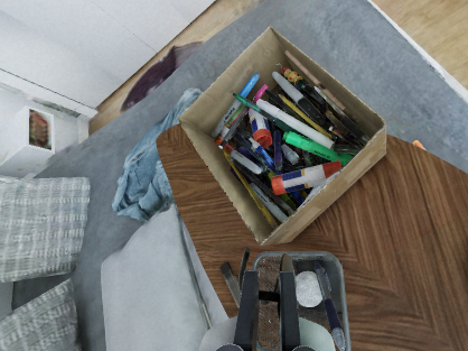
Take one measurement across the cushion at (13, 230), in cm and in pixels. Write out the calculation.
True size ≈ 45.2 cm
Opposite edges: (13, 281), (14, 178)
Size in pixels = √((14 - 13)² + (281 - 178)²) = 103 px
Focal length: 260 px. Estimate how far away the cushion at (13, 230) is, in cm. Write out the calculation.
Depth = focal length × true size / size in pixels = 260 × 45.2 / 103 = 114.1 cm
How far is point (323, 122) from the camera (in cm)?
37.9
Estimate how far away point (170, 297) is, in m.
0.719
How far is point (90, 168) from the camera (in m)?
1.384
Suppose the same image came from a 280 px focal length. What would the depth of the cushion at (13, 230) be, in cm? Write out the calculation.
Depth = focal length × true size / size in pixels = 280 × 45.2 / 103 = 122.9 cm
